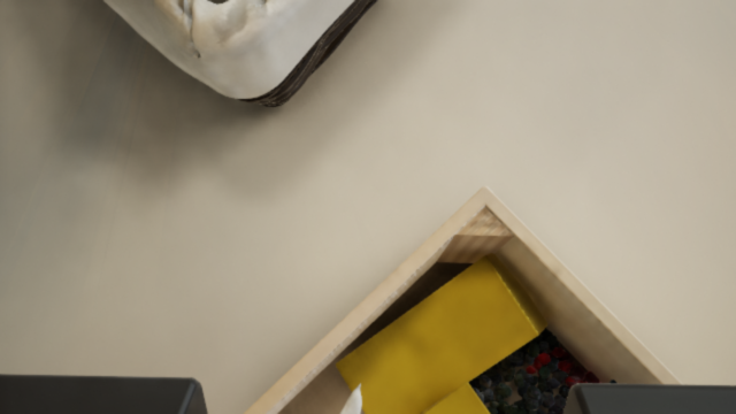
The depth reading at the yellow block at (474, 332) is 10 in.
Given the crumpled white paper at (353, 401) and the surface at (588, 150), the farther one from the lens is the surface at (588, 150).
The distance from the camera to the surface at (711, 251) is 11 in.
